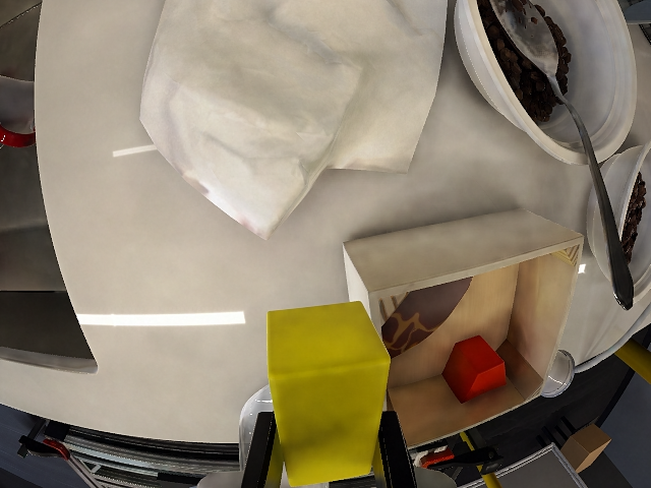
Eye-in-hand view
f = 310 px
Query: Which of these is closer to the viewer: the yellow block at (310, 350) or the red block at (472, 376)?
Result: the yellow block
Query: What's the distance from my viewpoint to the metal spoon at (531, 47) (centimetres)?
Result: around 13.6 centimetres
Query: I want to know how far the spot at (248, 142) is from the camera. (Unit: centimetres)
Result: around 11.0 centimetres
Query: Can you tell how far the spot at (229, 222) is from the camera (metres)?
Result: around 0.167 metres
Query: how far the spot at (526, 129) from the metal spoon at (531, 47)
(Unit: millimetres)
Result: around 86 millimetres
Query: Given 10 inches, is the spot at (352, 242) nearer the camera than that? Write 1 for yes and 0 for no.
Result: 1
